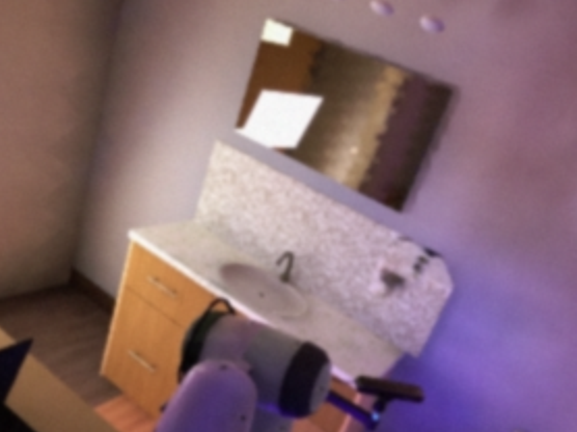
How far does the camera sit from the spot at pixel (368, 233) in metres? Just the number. 2.18
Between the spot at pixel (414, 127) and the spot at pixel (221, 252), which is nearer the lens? spot at pixel (414, 127)
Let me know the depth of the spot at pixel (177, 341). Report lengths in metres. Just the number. 2.35
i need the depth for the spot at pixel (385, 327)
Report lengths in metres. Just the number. 2.18
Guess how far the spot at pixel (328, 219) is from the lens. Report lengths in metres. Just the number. 2.27
